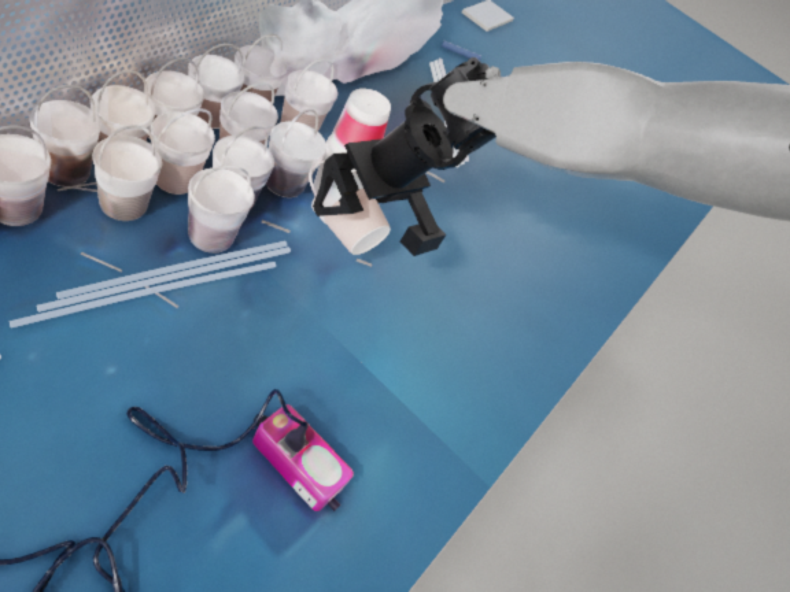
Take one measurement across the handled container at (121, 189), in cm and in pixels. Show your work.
True size ≈ 7.1 cm
Edges: (96, 177), (161, 168)
Size in the image = √((161 - 96)² + (177 - 168)²) = 66 px
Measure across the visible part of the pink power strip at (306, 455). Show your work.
True size ≈ 5.2 cm
Edges: (284, 477), (323, 440)
Size in the image = √((323 - 284)² + (477 - 440)²) = 54 px
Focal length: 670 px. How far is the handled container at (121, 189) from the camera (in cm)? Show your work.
Depth = focal length × true size / size in the image = 670 × 7.1 / 66 = 72.1 cm
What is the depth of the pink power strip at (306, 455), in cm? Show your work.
Depth = focal length × true size / size in the image = 670 × 5.2 / 54 = 64.5 cm
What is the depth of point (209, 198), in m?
0.805
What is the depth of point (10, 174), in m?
0.749
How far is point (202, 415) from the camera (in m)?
0.671
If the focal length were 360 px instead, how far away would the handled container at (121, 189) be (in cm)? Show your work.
Depth = focal length × true size / size in the image = 360 × 7.1 / 66 = 38.7 cm
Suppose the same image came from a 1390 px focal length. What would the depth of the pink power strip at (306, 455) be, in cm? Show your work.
Depth = focal length × true size / size in the image = 1390 × 5.2 / 54 = 133.9 cm
